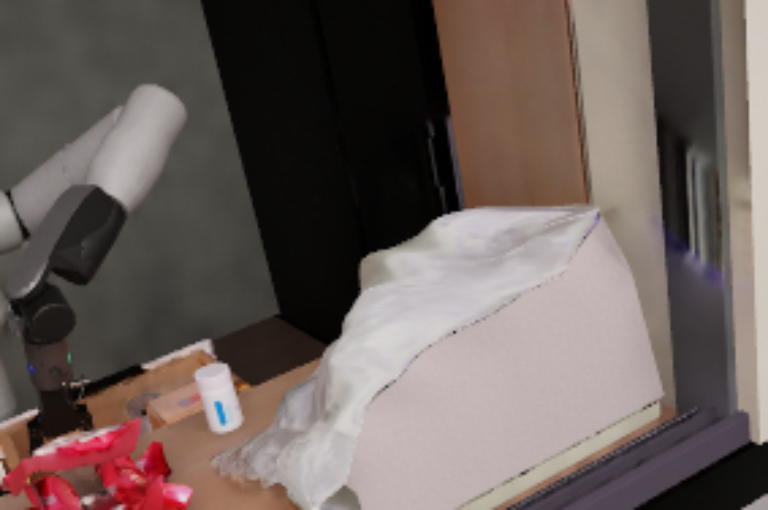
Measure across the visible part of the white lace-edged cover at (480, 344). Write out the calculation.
Real span ≈ 48.2 cm
Edges: (233, 477), (628, 265)
Span in pixels = √((628 − 233)² + (477 − 265)²) = 448 px
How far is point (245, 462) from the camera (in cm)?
102.4
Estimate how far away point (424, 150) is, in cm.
248.8
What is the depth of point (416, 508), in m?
0.83
